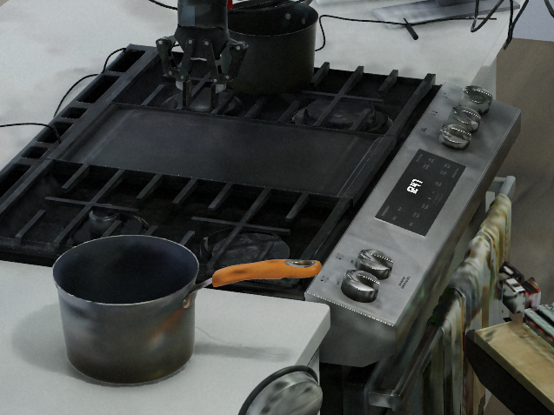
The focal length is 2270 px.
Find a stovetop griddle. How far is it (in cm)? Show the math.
Position in the image: (255, 154)
Endpoints: (69, 134), (377, 171)
Apparent span = √((377 - 69)² + (171 - 134)²) = 310 px
Actual span ≈ 50.0 cm
Depth = focal length · actual span / apparent span = 2270 · 50.0 / 310 = 366.1 cm
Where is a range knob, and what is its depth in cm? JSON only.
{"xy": [483, 98], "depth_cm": 371.0}
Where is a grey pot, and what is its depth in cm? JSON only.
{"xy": [116, 306], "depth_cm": 285.8}
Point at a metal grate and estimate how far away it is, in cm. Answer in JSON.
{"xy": [152, 184], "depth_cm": 340.4}
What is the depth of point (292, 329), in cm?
304.2
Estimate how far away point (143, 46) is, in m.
3.94
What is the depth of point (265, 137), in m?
3.56
